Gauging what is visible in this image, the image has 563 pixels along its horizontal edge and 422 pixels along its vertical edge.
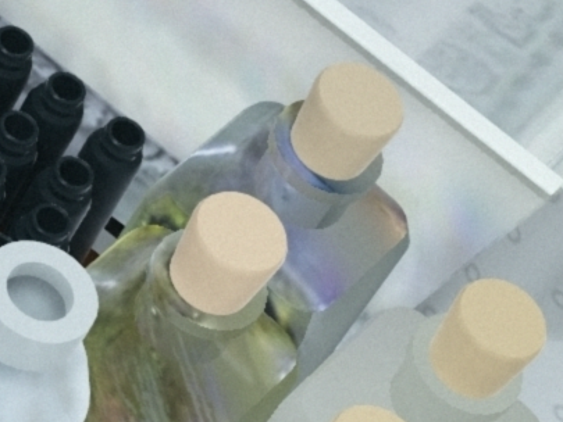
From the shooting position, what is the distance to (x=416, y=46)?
1.200m

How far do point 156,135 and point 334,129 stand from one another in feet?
0.497

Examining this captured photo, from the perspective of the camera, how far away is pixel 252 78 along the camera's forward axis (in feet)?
3.553

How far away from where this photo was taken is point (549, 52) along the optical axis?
1.230m

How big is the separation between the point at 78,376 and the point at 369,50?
19.5 cm

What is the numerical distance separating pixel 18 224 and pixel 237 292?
0.120 m

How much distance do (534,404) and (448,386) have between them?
18.8 cm

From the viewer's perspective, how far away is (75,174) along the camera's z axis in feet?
3.439

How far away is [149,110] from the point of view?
1110 millimetres

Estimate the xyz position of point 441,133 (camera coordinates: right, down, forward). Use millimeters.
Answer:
(49, -23, 1056)

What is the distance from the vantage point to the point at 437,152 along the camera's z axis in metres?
1.060

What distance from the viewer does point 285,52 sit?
1.072 metres

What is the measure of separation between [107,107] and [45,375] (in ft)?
0.809

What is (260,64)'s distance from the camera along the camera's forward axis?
42.47 inches

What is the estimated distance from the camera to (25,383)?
0.878 m

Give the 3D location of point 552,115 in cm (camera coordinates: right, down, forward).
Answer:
(9.4, -3.3, 120.6)

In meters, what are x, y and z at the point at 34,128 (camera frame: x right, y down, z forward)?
(-0.074, -0.025, 1.045)
